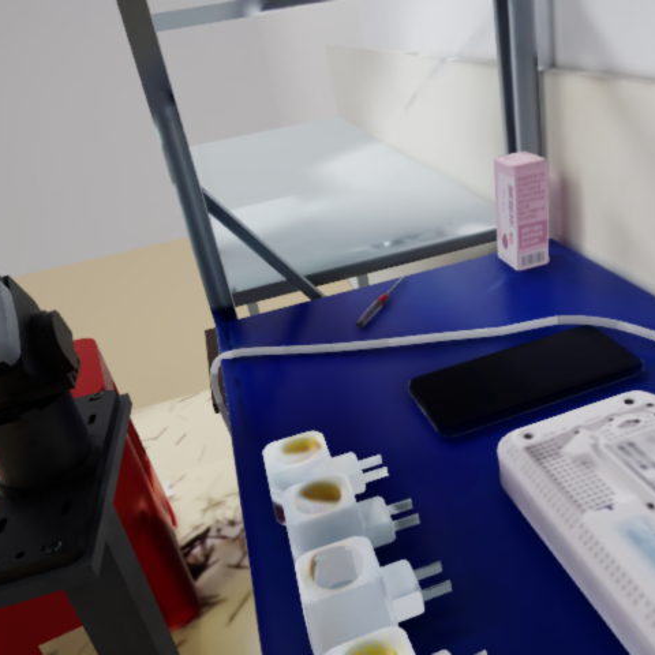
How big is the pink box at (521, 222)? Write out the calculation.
Physical size ≈ 12.8 cm
Edge pixels: (519, 151), (523, 270)
Apparent size = √((523 - 519)² + (270 - 151)²) = 119 px
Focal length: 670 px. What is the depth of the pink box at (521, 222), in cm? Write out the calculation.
Depth = focal length · physical size / apparent size = 670 · 12.8 / 119 = 72.1 cm
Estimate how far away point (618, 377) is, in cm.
50.6
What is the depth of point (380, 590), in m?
0.317
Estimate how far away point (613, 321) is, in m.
0.560
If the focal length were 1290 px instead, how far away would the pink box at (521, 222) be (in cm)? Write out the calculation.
Depth = focal length · physical size / apparent size = 1290 · 12.8 / 119 = 138.8 cm
